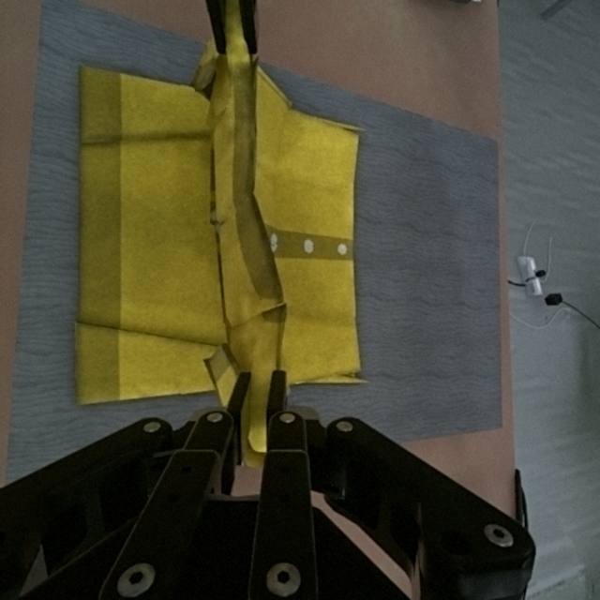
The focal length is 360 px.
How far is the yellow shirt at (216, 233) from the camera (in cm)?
30.1
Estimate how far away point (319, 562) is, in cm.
7.2
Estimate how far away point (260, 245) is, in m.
0.193
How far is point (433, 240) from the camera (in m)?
0.404
